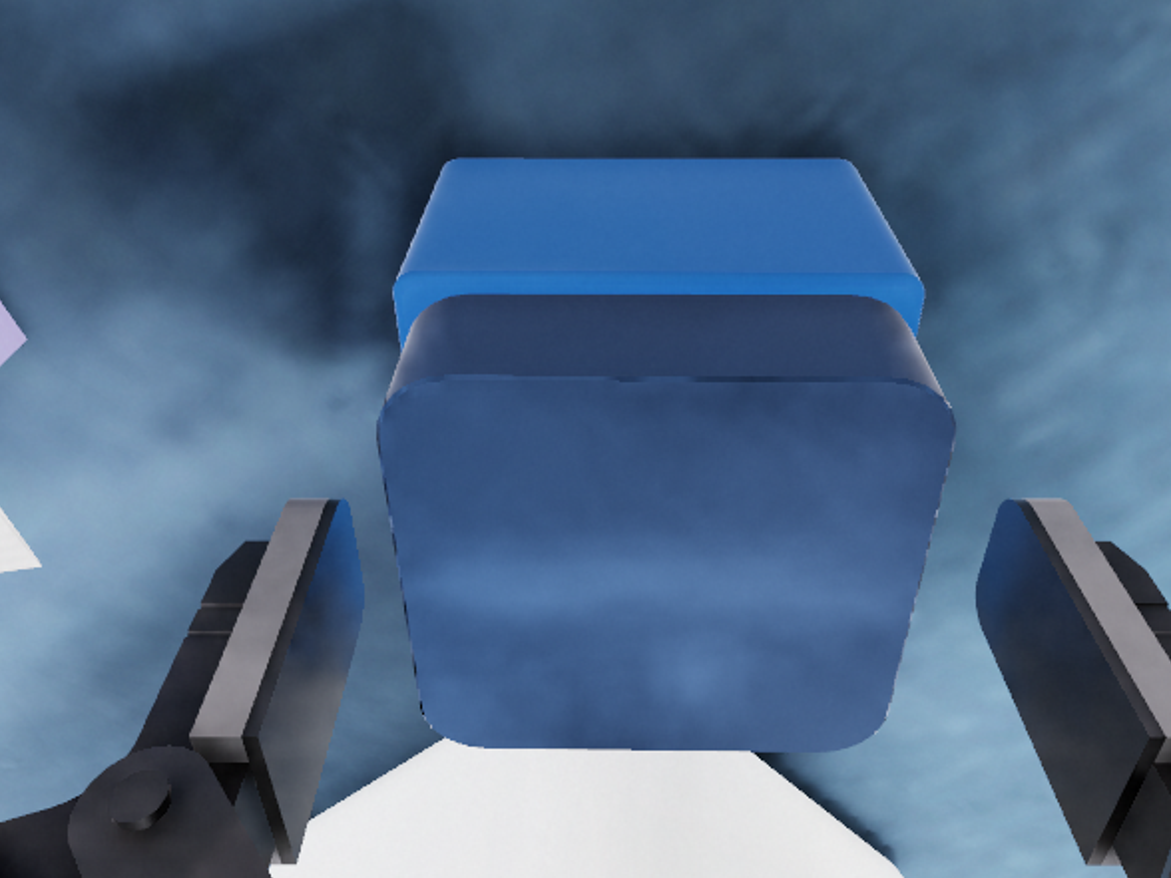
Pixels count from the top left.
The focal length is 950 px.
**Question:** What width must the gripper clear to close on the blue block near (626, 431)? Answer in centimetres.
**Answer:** 6.1 cm

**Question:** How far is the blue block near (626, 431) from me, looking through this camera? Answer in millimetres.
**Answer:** 99 mm

